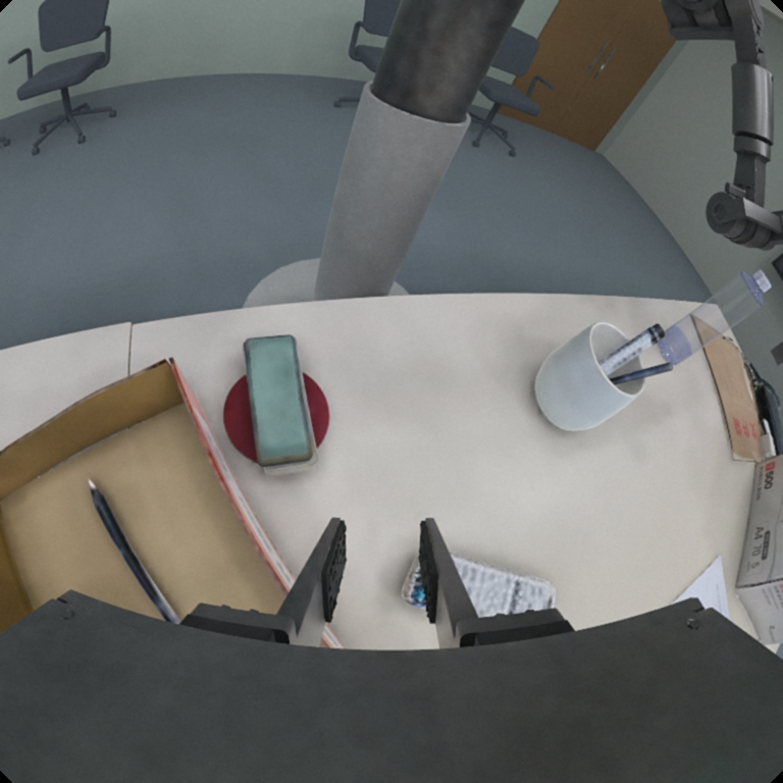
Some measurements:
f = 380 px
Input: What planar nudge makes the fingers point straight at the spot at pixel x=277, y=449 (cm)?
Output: left: 7.7 centimeters, up: 2.6 centimeters
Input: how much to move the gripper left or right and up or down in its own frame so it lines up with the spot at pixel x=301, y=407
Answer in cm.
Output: left: 6.4 centimeters, up: 5.5 centimeters
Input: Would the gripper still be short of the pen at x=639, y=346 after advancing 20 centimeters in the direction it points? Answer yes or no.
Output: no
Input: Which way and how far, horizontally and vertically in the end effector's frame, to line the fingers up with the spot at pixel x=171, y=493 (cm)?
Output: left: 16.5 centimeters, down: 1.1 centimeters
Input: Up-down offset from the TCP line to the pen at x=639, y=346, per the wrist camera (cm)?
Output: up: 11.0 centimeters
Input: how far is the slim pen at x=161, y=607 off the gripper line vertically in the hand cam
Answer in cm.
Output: down: 8.4 centimeters
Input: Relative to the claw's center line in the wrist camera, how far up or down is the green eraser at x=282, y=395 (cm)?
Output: up: 6.4 centimeters
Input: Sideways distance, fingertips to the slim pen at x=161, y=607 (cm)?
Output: left: 16.0 centimeters
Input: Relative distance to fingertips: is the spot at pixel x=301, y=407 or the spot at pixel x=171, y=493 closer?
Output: the spot at pixel x=301, y=407
